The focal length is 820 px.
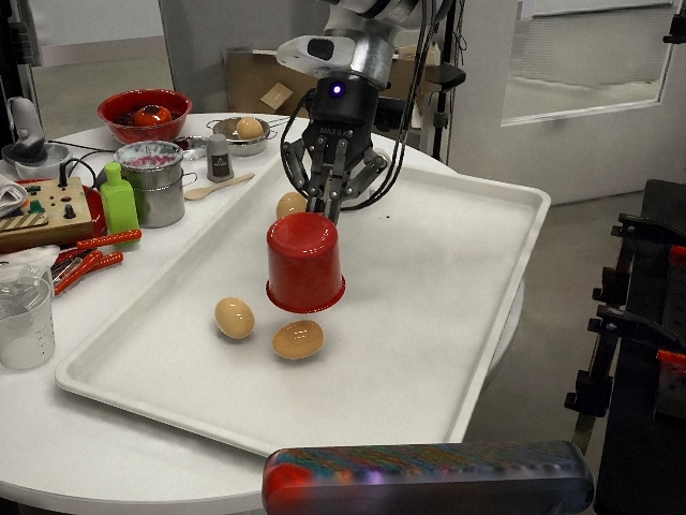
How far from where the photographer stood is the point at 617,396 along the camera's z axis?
77.7 cm

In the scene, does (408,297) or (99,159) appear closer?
(408,297)

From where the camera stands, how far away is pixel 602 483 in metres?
0.691

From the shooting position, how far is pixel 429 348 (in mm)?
1003

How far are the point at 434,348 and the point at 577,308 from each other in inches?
54.40

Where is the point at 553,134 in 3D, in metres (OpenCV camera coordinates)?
(0.651, -0.380, 2.546)

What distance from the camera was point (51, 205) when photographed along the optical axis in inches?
46.31

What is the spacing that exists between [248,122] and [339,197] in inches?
20.45

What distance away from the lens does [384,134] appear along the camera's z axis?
1.670 metres

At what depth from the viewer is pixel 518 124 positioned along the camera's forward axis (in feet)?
8.146

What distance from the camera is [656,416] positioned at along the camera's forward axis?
748 mm

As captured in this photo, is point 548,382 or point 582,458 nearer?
point 582,458

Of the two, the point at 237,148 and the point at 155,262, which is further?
the point at 237,148

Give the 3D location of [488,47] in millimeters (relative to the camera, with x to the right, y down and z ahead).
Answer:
(407, -587, 2304)

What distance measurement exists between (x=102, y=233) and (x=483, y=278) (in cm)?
54.0

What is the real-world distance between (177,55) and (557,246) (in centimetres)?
135.7

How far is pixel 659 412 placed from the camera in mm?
744
